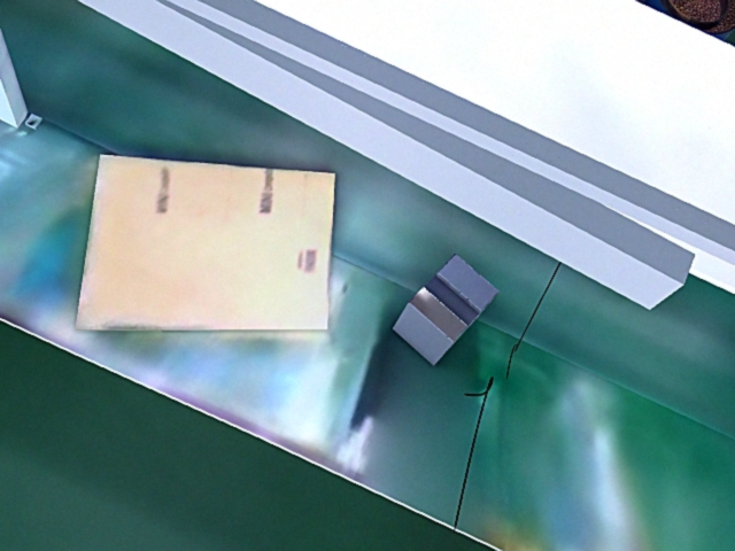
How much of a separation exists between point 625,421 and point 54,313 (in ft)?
3.988

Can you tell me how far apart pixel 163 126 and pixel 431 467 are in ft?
3.124

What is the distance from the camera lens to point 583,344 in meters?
1.945

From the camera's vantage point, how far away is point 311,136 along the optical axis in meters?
2.029

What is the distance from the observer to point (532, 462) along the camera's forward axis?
5.979 ft

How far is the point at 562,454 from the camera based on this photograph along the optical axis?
184.0 cm

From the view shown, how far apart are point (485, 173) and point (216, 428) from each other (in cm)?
178.2

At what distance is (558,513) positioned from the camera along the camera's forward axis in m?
1.791

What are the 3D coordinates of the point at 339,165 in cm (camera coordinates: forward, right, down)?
(201.2, -6.4, -25.1)

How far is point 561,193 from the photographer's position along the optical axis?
91.1 centimetres

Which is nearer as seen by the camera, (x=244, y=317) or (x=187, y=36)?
(x=187, y=36)

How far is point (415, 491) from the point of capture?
1759 millimetres

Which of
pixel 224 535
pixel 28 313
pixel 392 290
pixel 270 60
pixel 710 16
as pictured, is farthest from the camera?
pixel 224 535

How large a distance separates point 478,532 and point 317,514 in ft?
2.684

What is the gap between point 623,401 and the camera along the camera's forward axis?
6.259 ft

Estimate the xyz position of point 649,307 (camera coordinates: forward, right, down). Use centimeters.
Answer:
(95.9, 30.8, 3.4)

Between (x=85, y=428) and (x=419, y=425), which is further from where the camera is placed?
(x=85, y=428)
